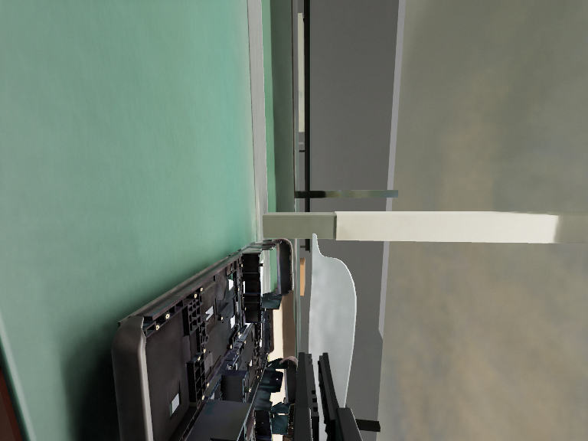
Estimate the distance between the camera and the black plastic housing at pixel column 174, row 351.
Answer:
11.3 centimeters
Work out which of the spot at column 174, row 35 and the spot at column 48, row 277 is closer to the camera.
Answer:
the spot at column 48, row 277
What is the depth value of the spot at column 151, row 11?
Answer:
11.7 centimeters
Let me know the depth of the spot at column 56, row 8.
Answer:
7.4 centimeters
